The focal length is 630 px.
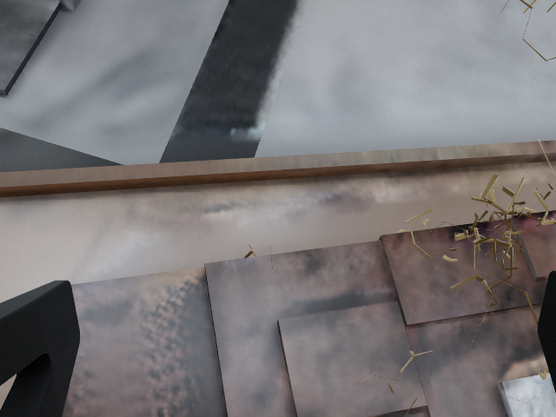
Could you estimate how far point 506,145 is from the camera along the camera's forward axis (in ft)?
1.277

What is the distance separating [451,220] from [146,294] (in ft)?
0.604

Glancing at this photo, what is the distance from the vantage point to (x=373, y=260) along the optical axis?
31.7cm

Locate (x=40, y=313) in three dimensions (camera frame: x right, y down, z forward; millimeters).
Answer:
(-39, 17, 104)

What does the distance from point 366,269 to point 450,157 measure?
4.27 inches

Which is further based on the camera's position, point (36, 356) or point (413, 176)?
point (413, 176)

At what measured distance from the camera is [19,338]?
0.097 meters

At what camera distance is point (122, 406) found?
0.274 m

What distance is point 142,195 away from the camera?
1.160 ft

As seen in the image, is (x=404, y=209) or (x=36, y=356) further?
(x=404, y=209)

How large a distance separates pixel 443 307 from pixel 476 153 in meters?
0.123

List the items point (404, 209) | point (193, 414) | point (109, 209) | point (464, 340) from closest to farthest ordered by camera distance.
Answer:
point (193, 414), point (464, 340), point (109, 209), point (404, 209)

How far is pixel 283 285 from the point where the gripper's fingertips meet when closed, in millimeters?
186

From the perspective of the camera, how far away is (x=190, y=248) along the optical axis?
0.342 meters

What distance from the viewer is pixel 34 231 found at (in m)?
0.336

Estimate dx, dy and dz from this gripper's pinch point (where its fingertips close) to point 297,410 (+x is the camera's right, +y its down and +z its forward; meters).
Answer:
(0.003, 0.070, 0.154)

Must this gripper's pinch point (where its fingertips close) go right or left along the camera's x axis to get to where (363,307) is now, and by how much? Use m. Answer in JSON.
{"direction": "right", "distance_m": 0.035}

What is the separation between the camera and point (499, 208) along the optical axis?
0.181 metres

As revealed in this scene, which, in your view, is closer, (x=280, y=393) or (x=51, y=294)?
(x=51, y=294)

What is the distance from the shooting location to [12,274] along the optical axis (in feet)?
1.061

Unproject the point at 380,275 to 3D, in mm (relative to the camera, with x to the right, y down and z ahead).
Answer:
(51, 34, 313)

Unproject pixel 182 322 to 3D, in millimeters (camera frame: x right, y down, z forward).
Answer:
(-45, 53, 294)

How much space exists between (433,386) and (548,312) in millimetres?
184

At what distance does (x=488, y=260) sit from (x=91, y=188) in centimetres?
21.5

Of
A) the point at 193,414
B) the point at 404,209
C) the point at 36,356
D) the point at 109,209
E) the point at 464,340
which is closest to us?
the point at 36,356

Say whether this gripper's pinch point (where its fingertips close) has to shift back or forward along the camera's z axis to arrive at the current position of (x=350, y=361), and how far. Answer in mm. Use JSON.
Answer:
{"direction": "forward", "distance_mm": 166}

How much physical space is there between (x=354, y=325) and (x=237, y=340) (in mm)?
55
